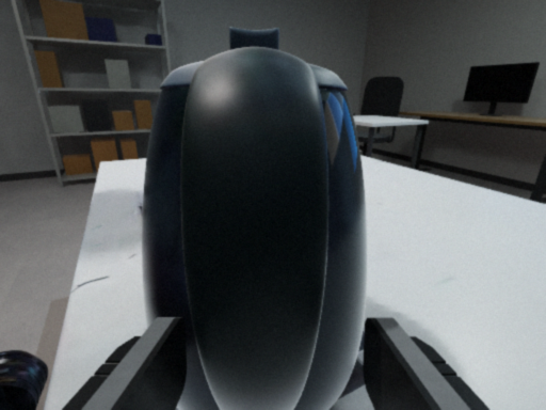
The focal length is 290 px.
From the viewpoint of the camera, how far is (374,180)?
68.9cm

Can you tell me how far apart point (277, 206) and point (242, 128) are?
0.77 inches

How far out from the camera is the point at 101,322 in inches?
10.24

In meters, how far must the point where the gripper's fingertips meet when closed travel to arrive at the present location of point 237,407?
0.025

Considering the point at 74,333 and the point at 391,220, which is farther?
the point at 391,220

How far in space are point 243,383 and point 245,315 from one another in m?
0.026

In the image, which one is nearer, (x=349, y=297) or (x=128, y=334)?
(x=349, y=297)

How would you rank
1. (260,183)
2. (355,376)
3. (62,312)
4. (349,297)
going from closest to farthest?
(260,183) < (349,297) < (355,376) < (62,312)

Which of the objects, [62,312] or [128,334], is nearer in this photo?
[128,334]

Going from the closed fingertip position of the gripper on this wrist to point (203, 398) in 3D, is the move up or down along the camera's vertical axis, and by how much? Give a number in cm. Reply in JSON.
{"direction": "down", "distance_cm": 6.6}

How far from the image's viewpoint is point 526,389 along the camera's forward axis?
8.10 inches

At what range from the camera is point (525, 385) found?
0.208 m

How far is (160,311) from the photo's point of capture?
0.529 feet

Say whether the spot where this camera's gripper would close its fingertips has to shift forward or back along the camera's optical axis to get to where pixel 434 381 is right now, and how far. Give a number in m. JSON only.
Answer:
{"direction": "back", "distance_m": 0.026}

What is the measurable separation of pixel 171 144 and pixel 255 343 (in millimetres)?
108

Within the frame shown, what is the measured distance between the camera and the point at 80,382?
207 mm

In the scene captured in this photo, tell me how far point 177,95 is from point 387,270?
0.297 meters

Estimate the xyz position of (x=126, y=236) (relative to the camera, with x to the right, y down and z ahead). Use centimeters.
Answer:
(-20.8, 4.5, 41.4)

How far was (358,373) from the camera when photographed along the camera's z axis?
0.216 meters

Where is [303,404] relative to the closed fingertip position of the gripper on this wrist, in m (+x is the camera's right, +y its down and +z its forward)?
(0.017, 0.071, 0.084)

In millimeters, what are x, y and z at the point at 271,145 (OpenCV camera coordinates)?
(0, -13, 67)

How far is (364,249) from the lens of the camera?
17.5cm

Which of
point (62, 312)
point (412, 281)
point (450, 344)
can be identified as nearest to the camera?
point (450, 344)

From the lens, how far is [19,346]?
1157 mm

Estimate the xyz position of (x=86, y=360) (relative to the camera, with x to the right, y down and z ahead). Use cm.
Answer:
(-14.2, 11.9, 22.4)

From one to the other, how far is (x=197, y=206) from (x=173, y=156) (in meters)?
0.087

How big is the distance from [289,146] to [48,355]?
1483mm
